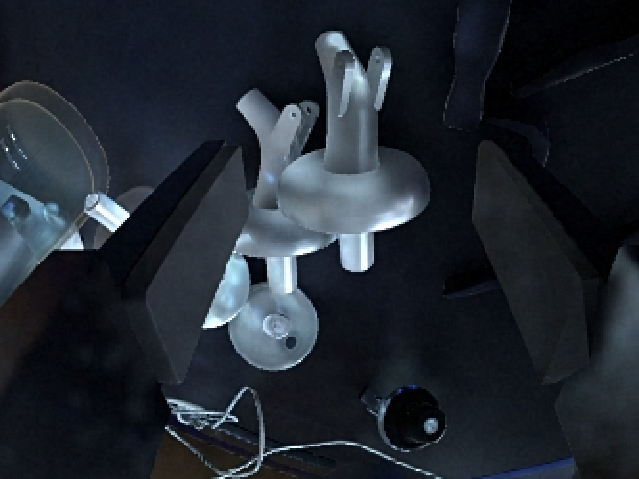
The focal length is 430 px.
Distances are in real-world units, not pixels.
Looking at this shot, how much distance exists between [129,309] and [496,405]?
215 millimetres

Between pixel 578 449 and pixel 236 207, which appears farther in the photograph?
pixel 236 207

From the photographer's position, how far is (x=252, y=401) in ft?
1.08

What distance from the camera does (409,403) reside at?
19.9cm

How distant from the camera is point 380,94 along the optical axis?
83 millimetres

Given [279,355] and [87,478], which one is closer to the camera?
[87,478]

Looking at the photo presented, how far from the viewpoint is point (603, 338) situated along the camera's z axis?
1.40 inches

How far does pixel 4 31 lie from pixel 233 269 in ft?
0.42

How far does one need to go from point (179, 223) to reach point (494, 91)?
0.07 m

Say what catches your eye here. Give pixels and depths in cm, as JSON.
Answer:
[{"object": "dark curved strip", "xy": [607, 43], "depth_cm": 6.1}]

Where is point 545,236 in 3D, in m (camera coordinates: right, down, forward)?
(0.026, 0.000, 0.045)

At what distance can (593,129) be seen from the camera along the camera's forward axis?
8.3cm

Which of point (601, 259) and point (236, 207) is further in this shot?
point (236, 207)

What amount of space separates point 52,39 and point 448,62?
12.2 centimetres

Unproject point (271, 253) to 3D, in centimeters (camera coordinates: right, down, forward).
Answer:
(-1.1, 0.3, 10.2)

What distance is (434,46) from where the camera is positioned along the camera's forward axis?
84 millimetres

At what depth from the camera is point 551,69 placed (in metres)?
0.07

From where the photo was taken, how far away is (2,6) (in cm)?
10.8
